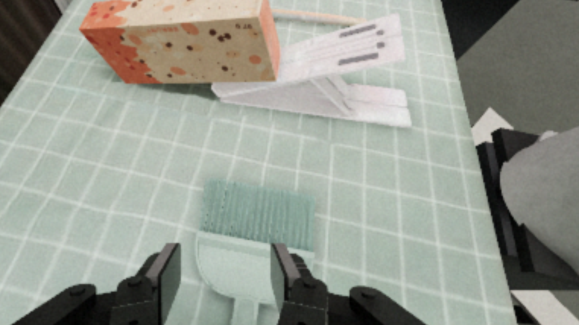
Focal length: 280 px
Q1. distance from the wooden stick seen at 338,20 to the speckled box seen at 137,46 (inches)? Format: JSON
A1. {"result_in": 12.4}

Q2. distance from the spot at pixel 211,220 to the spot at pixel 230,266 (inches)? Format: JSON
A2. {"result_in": 1.9}

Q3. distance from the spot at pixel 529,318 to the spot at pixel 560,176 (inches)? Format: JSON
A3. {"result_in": 32.6}

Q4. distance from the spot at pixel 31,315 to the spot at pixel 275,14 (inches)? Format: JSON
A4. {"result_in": 18.2}

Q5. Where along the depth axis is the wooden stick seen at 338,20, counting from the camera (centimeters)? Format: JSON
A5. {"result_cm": 45.6}

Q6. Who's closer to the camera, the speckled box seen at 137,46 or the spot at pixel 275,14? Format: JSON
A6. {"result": "speckled box seen at 137,46"}

